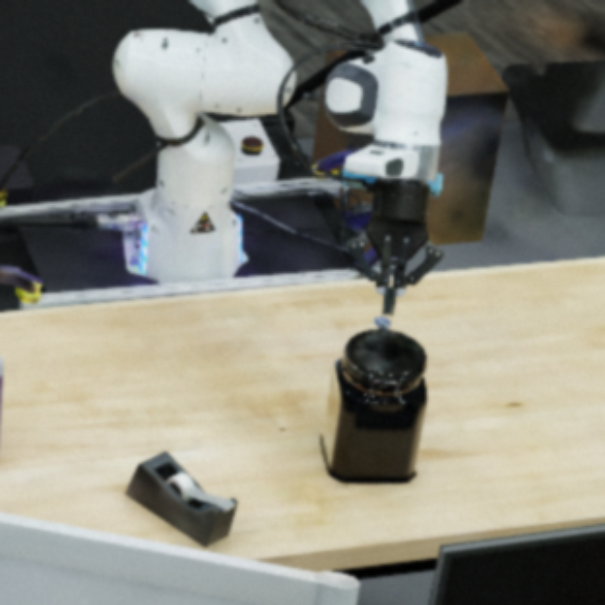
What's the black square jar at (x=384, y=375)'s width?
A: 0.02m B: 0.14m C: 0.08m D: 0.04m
B: 0.14m
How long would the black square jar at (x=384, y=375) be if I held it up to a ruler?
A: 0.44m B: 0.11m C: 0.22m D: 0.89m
C: 0.22m
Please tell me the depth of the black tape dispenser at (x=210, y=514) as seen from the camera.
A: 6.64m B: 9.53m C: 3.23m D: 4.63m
C: 3.23m
